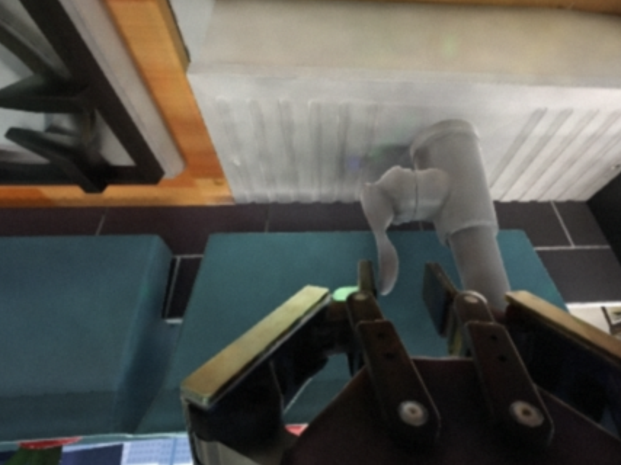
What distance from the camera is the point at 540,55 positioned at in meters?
0.197

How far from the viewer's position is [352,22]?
21.7cm

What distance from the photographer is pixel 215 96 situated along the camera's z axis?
0.634ft

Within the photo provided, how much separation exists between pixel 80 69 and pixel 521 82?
0.229 metres

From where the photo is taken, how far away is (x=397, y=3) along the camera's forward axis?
0.757 feet

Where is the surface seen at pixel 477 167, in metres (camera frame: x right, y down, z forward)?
(0.103, -0.040, 0.184)

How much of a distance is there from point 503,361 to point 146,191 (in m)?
0.267

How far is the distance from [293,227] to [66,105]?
0.511ft

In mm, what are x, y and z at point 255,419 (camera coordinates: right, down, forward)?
(-12, 43, 76)

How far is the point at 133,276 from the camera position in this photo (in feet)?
0.701

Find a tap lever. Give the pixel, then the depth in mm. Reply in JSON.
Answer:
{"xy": [399, 189], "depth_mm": 181}

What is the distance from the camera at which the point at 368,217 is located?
0.623ft

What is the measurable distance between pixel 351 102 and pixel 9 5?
0.153 metres

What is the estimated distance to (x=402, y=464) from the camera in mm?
64

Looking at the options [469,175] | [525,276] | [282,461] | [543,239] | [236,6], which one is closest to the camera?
[282,461]

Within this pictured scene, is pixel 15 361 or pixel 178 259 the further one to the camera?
pixel 178 259

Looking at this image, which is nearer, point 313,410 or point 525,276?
point 313,410

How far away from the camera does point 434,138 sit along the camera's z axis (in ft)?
0.654
